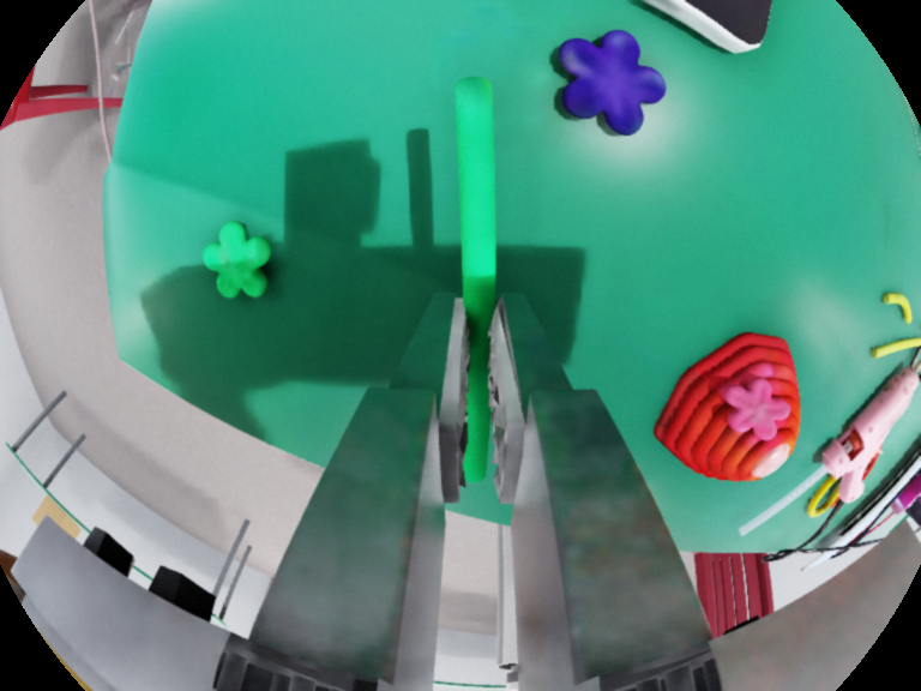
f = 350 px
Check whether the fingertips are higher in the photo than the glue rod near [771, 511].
yes
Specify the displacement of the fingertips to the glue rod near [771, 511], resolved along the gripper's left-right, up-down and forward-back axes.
right: 9 inches / down: 6 inches / forward: 1 inch
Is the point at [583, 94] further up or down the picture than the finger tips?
up
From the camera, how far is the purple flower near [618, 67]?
3 inches
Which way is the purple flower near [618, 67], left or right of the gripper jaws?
right
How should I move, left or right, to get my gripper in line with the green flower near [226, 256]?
left
